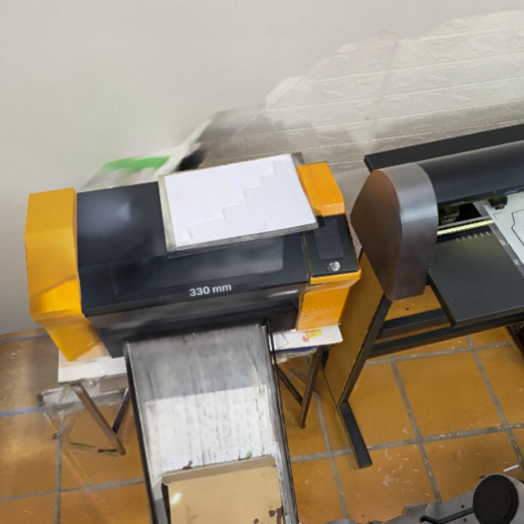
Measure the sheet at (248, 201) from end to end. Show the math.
True span ~ 33.5 cm
Edges: (162, 216), (314, 191)
Apparent span = sqrt((314 - 162)**2 + (216 - 191)**2) = 154 px
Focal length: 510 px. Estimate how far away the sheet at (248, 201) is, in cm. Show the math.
Depth = focal length * true span / apparent span = 510 * 33.5 / 154 = 110.9 cm
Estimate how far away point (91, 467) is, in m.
1.817
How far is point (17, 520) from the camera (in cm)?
173.5
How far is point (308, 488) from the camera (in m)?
1.750
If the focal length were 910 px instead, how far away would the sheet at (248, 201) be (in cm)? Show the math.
Depth = focal length * true span / apparent span = 910 * 33.5 / 154 = 198.0 cm
